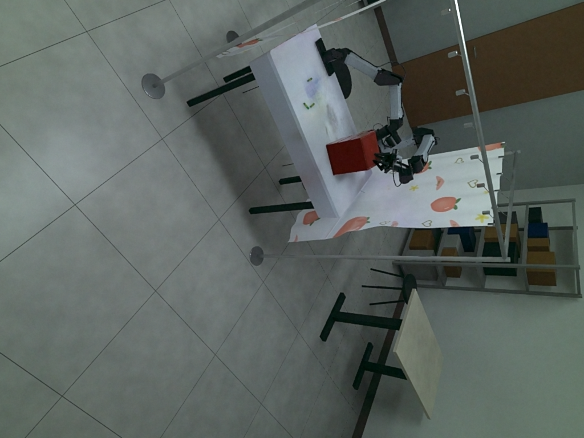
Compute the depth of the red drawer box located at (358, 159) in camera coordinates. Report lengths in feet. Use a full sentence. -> Looking through the camera, the red drawer box located at (358, 159) is about 6.2 feet away.
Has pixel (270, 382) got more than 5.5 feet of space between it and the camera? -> yep
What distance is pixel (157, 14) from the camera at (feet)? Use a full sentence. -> Seen from the camera, pixel (157, 14) lies at a depth of 6.7 feet.
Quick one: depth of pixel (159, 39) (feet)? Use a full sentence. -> Pixel (159, 39) sits 6.7 feet from the camera.
